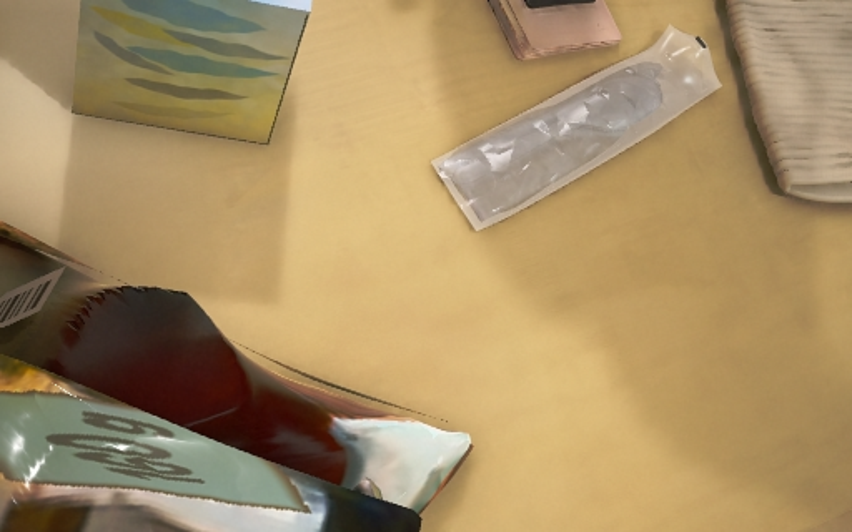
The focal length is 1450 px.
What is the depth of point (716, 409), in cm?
81.4
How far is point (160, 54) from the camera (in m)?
0.733
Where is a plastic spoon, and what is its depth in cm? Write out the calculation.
Pixel: (516, 170)
Edge pixels: (561, 91), (603, 162)
Apparent span = sqrt((603 - 561)**2 + (162 - 91)**2) = 82 px
Physical span ~ 5.0 cm
Distance = focal length * physical span / apparent span = 1450 * 5.0 / 82 = 88.4 cm
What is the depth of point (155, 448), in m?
0.616
